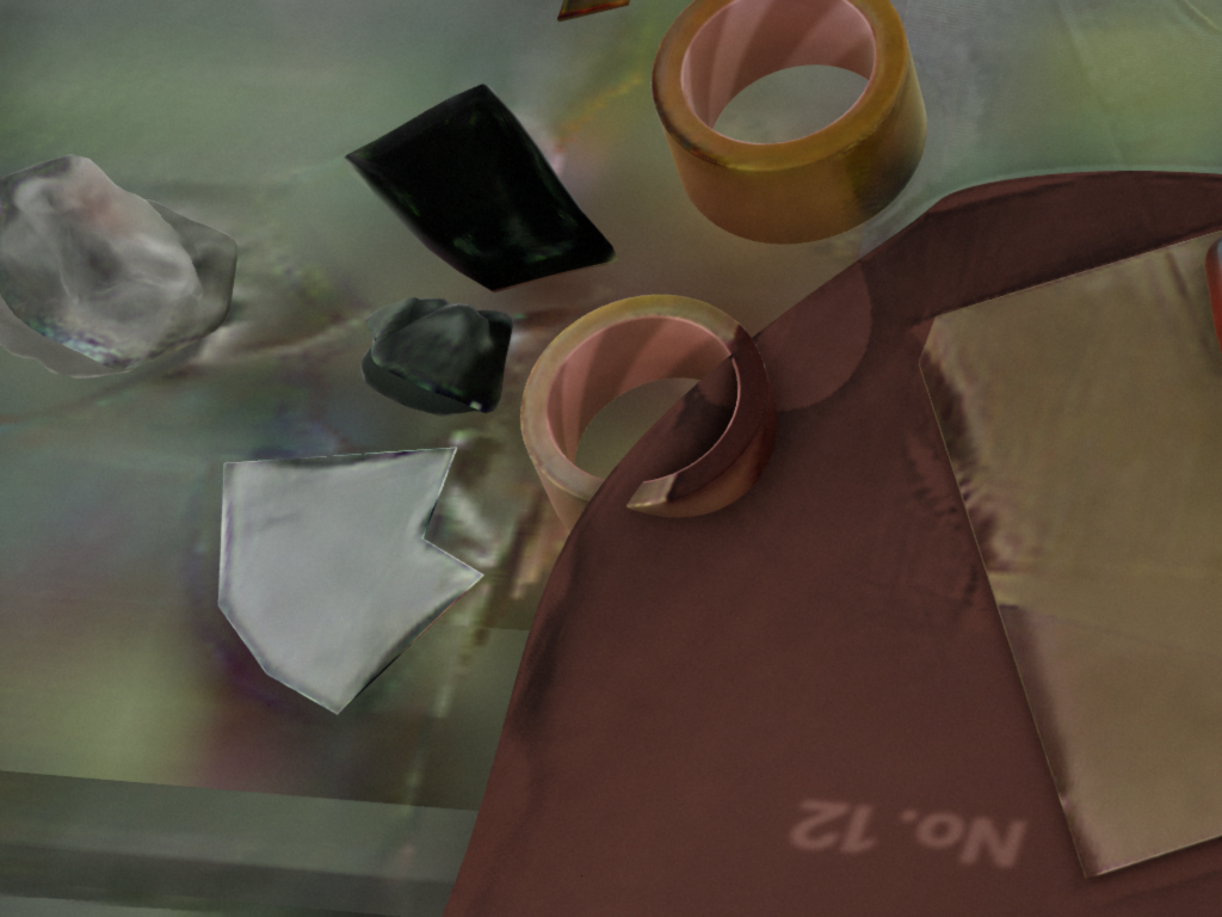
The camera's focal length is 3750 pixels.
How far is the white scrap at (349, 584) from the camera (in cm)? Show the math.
True size ≈ 11.1 cm
Endpoints: (218, 593), (483, 575)
Apparent size = √((483 − 218)² + (593 − 575)²) = 266 px
Distance from the camera = focal length × true size ÷ apparent size = 3750 × 11.1 ÷ 266 = 156.5 cm
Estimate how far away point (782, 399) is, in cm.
148.5
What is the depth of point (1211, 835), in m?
1.366
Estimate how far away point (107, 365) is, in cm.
157.8
